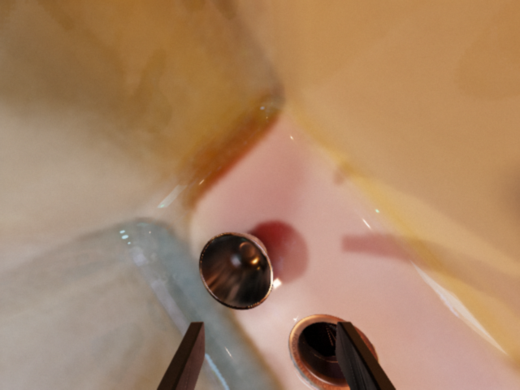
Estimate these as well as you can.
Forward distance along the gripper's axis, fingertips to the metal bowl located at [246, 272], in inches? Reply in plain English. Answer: Moving straight along its axis, the tool tip reaches the level of the metal bowl after 5.0 inches.
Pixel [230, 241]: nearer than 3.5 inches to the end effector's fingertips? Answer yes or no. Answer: no
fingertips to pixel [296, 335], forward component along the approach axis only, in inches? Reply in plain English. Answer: Moving straight along its axis, the tool tip reaches the level of pixel [296, 335] after 4.7 inches.
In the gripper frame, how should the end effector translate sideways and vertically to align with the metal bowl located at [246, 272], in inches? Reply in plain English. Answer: The in-plane displacement from the gripper axis to the metal bowl located at [246, 272] amounts to 1.0 inches left and 1.8 inches down.
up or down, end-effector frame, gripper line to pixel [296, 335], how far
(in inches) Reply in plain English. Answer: Measured in the wrist cam image, pixel [296, 335]'s vertical distance from the end effector's aim line is 5.5 inches down.
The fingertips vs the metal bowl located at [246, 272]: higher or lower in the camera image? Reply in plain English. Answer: In the camera image, the fingertips appear lower than the metal bowl located at [246, 272].
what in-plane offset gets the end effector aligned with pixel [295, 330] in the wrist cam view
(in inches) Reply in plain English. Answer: Centering the claw on pixel [295, 330] means moving it 1.8 inches right and 5.2 inches down.
